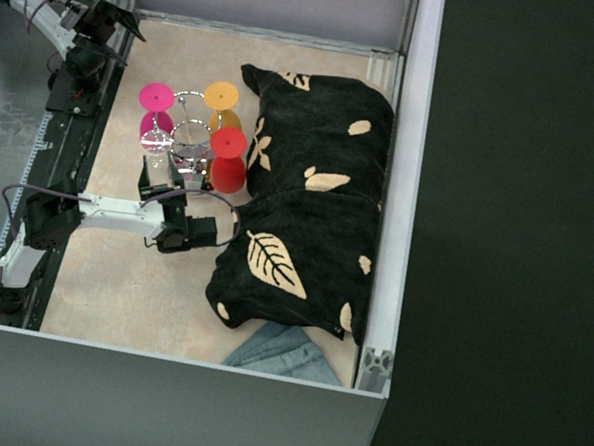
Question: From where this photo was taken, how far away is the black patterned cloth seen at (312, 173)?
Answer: 1.97 metres

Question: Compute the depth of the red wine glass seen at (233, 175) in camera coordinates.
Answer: 2.02 metres

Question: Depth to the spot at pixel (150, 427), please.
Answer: 1.35 metres

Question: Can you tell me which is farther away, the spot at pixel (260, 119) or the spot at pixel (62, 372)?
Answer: the spot at pixel (260, 119)

